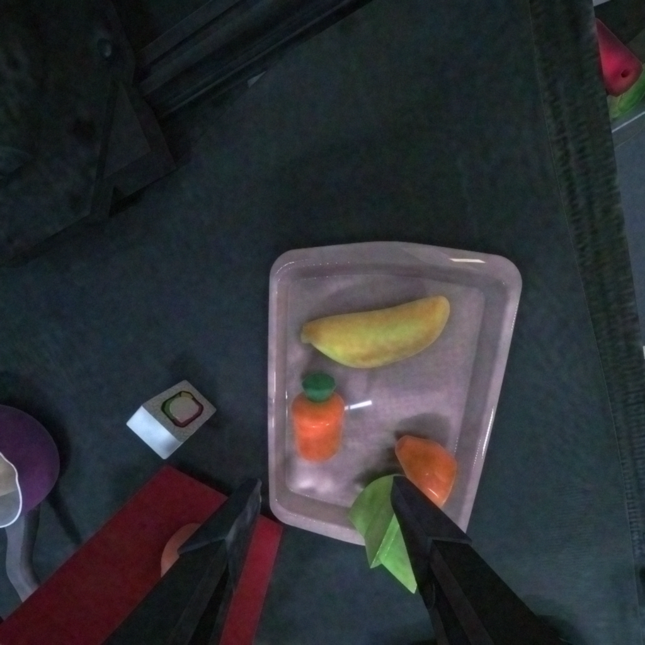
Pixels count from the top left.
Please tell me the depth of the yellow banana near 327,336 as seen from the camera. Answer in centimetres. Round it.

It's 11 cm away.

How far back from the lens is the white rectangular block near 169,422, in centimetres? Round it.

13 cm or so.

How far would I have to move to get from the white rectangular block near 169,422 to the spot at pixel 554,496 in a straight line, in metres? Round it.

The distance is about 0.28 m.

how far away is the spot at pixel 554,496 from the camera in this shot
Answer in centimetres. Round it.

I'd say 14 cm.

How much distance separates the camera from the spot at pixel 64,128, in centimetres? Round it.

Depth: 11 cm.

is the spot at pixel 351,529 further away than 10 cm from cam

Yes.

